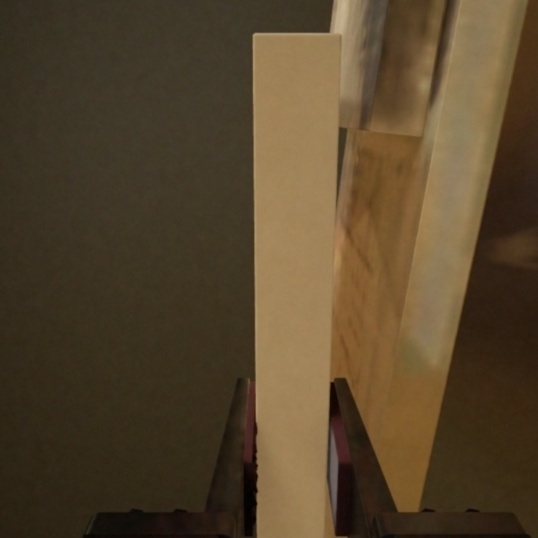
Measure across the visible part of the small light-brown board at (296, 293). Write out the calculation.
Actual size ≈ 1.8 cm
Edges: (255, 293), (333, 293)
Size in the image = 333 - 255 = 78 px
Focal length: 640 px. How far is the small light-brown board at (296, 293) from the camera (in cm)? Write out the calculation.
Depth = focal length · actual size / size in the image = 640 · 1.8 / 78 = 14.8 cm
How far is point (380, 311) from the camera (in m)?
0.257
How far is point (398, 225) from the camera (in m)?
0.240
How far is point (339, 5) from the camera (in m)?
0.342
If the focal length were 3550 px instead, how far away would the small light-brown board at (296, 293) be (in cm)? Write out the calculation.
Depth = focal length · actual size / size in the image = 3550 · 1.8 / 78 = 81.9 cm
